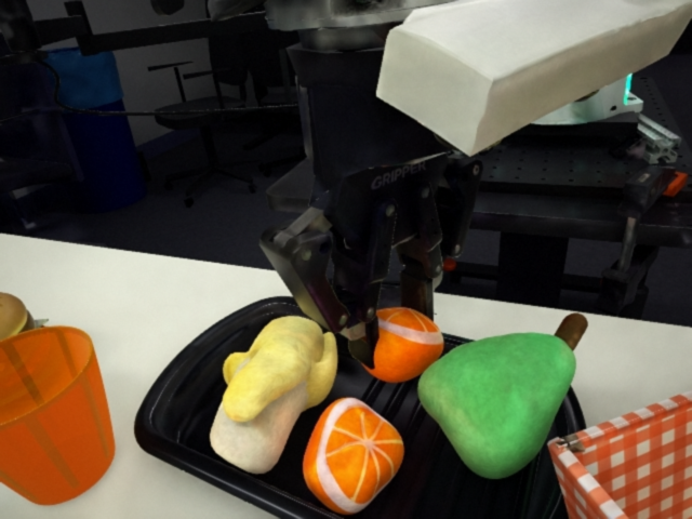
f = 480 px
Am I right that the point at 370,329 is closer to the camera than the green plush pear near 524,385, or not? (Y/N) N
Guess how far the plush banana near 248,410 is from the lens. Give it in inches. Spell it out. nine inches
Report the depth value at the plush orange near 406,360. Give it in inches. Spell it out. ten inches
